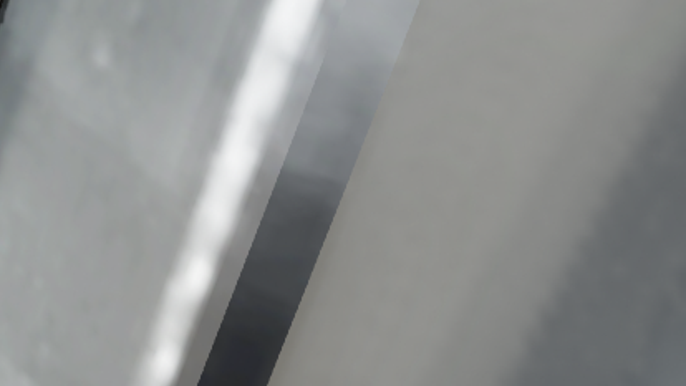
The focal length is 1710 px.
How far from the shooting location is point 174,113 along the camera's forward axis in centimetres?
11.4

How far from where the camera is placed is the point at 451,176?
0.12 metres

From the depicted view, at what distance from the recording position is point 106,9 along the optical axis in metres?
0.12

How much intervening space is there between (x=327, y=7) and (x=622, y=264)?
0.04m

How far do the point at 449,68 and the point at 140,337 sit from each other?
27 millimetres

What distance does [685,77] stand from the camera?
0.433 ft

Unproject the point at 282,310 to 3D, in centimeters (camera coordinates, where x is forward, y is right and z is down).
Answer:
(11.0, -0.4, 0.8)

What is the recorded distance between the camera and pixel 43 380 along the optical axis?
0.397 ft

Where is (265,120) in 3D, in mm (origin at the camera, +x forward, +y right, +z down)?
(108, -5, -5)

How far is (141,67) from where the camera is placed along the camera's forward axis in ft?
0.38

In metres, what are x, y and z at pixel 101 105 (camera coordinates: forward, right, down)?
(0.118, -0.017, -0.006)

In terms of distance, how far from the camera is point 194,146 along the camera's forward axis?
11.2 cm

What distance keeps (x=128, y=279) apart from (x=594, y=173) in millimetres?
36

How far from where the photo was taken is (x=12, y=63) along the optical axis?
125 millimetres

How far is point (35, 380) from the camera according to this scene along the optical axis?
122 mm
